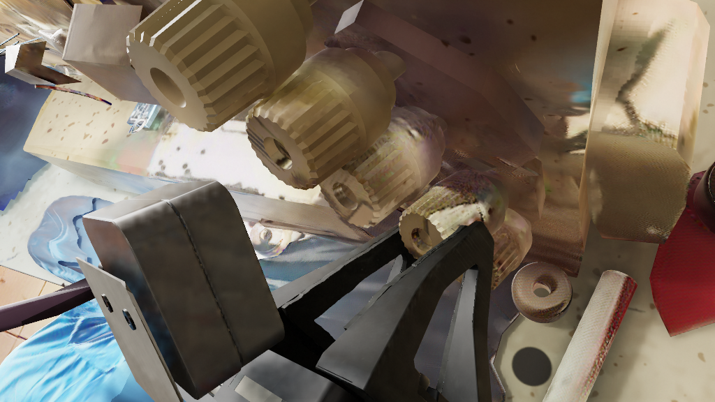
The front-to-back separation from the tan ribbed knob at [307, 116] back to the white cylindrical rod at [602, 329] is 0.194 meters.
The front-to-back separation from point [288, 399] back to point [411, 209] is 0.055 meters.
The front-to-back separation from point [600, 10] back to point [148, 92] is 0.051 meters.
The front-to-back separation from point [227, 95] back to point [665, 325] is 0.218 meters.
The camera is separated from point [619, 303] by 0.316 meters.
